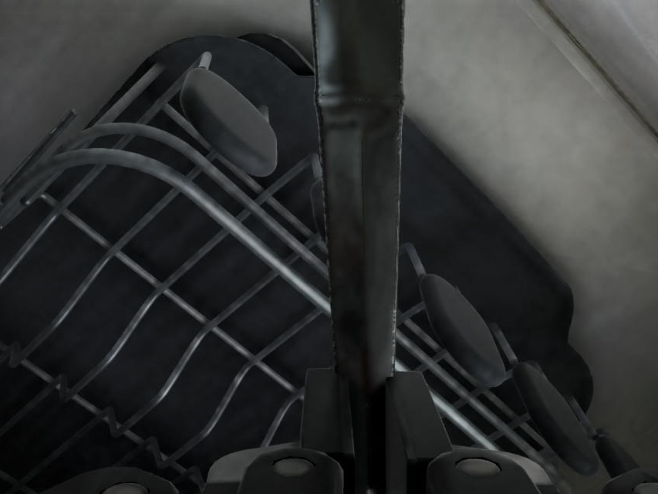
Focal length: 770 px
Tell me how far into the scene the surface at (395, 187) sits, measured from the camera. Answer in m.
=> 0.135
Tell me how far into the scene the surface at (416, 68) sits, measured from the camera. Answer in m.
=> 0.362
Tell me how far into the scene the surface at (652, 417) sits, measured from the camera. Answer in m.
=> 0.467
